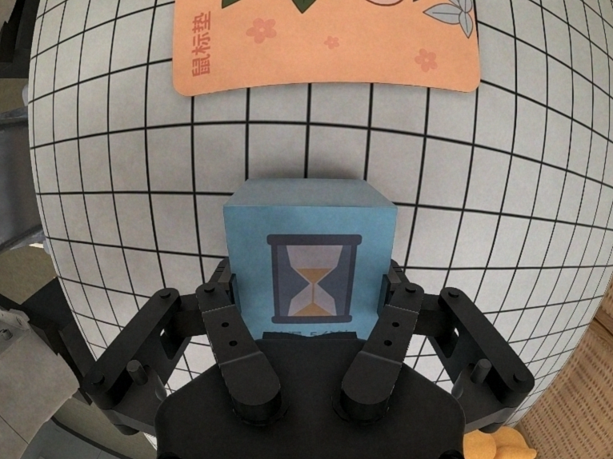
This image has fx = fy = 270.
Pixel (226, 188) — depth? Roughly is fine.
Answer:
17 cm
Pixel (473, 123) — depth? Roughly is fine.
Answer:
15 cm
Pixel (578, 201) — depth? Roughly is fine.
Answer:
17 cm
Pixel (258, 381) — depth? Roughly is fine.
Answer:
6 cm
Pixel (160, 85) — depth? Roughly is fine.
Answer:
15 cm
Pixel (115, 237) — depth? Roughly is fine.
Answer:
19 cm
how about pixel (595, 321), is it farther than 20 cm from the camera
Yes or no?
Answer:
yes
